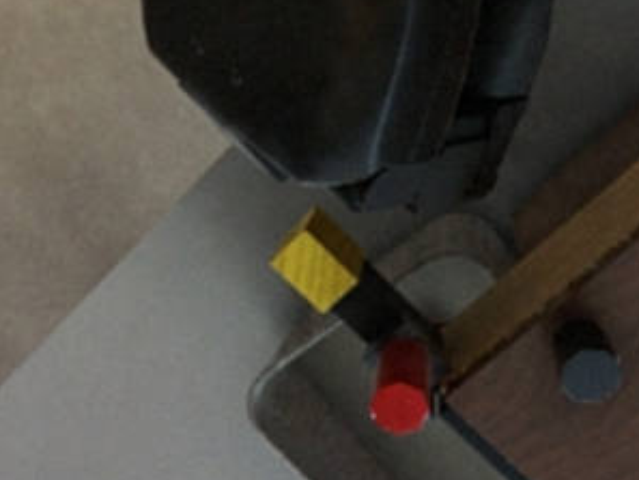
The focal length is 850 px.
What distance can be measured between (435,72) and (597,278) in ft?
0.222

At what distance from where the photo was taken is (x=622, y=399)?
0.214 meters

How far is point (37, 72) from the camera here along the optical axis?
1.107 meters

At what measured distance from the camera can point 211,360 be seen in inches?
13.95

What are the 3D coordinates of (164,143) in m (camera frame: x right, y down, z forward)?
(-0.193, -0.121, 1.113)

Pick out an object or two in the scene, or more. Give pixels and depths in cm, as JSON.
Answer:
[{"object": "peg", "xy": [396, 403], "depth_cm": 20.6}]

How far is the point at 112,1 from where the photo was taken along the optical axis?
106.6 cm

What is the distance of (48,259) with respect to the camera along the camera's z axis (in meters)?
1.187

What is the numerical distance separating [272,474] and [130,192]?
82.0 cm

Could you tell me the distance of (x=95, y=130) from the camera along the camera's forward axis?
1120 mm

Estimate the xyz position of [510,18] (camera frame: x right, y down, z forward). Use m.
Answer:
(0.046, -0.053, 0.205)

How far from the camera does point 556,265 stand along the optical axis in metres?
0.228

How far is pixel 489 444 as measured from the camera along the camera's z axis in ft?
0.761
